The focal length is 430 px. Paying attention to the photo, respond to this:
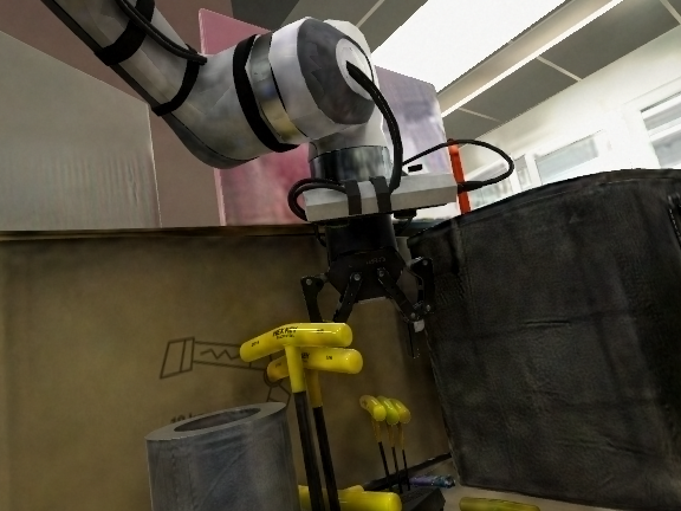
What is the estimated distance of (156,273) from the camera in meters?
0.412

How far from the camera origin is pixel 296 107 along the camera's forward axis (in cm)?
34.1

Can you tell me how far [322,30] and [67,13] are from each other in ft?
0.573

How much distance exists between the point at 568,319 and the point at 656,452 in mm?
130

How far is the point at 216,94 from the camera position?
0.358 metres

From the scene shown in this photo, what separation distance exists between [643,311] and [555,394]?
0.114 metres

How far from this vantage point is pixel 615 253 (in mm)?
411

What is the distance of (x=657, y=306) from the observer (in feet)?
1.312

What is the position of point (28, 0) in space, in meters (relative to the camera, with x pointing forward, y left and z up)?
(1.070, 0.776, 0.635)

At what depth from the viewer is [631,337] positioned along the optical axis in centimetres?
39.2

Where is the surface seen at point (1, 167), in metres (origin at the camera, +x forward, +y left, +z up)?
(0.475, 0.374, 0.097)

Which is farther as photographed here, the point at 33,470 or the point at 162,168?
the point at 162,168

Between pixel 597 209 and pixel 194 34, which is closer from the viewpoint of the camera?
pixel 597 209

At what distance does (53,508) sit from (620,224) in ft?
1.808

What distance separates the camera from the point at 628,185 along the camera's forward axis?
433 mm

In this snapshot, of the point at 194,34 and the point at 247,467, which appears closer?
the point at 247,467

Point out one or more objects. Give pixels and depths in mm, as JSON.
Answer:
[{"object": "largest hex key", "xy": [326, 332], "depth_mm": 347}, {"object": "large hex key", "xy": [313, 357], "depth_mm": 374}, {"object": "thinnest small hex key", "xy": [400, 406], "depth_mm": 455}, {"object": "thickest small hex key", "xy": [369, 402], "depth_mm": 441}]

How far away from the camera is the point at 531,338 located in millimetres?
439
